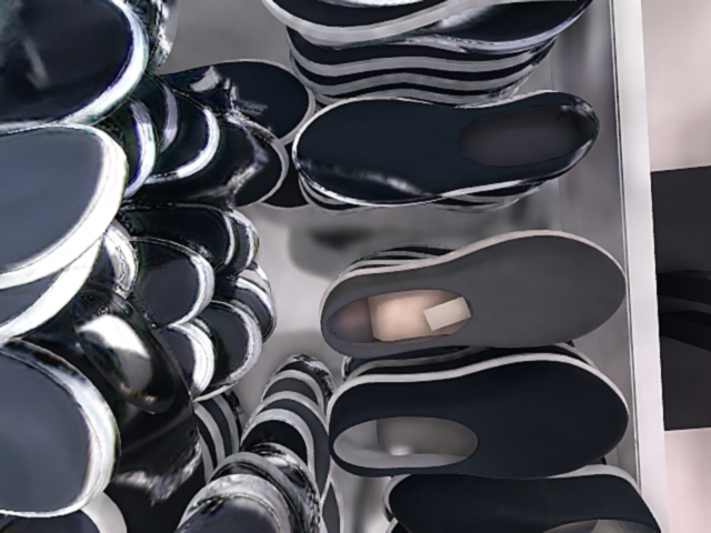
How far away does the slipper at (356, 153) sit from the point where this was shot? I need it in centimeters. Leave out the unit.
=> 34.4
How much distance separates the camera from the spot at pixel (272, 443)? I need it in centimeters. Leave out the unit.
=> 37.5
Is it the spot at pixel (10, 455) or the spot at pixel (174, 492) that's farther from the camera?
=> spot at pixel (174, 492)
